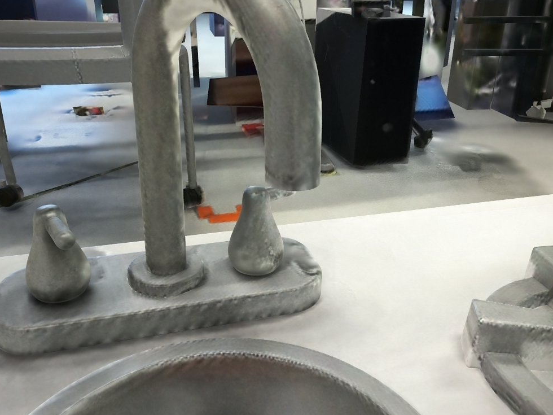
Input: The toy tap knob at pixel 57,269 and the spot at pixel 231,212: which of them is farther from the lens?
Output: spot at pixel 231,212
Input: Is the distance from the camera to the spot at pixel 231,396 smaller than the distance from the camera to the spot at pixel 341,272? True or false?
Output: true
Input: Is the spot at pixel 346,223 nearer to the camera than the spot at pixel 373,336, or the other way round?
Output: spot at pixel 373,336
